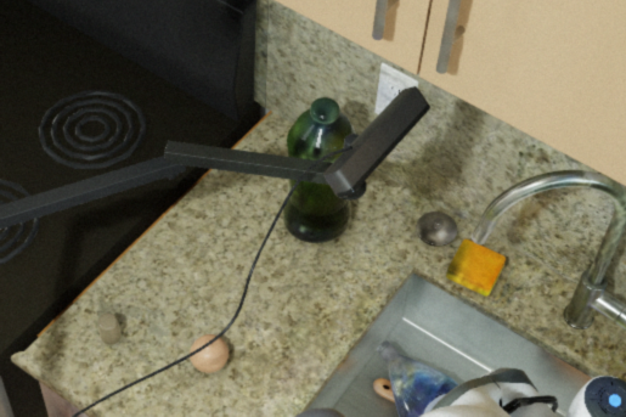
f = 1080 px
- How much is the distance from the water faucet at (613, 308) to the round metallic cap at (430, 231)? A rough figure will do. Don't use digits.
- Thirty-two centimetres
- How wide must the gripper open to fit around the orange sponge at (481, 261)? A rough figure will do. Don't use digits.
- Eight centimetres
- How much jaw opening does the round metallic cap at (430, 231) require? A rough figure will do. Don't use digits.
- Seven centimetres
